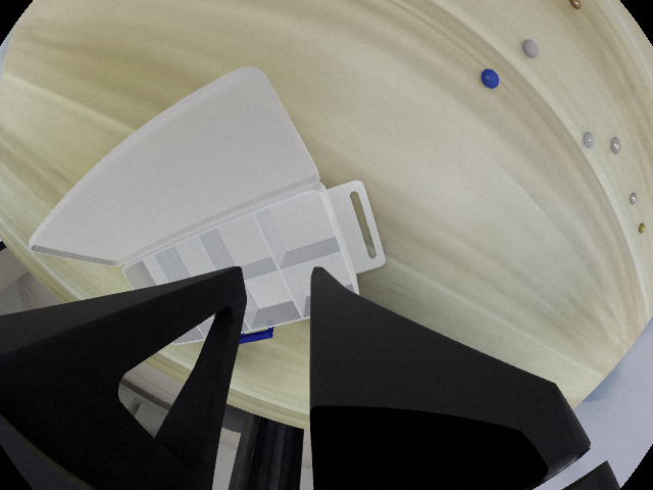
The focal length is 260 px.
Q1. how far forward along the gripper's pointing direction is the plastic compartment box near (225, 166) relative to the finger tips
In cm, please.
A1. The plastic compartment box near (225, 166): 1.3 centimeters.

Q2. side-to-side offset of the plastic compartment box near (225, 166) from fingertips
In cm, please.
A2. About 1.8 centimeters left.

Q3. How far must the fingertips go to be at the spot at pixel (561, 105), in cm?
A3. Close to 19.6 centimeters.

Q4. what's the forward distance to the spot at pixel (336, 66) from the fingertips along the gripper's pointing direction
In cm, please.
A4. Something like 5.9 centimeters.

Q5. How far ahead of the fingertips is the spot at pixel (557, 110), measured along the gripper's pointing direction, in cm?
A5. That'd be 5.7 centimeters.

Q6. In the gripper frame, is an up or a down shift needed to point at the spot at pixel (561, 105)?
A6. Go up.

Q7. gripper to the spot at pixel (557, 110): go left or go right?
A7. The answer is right.

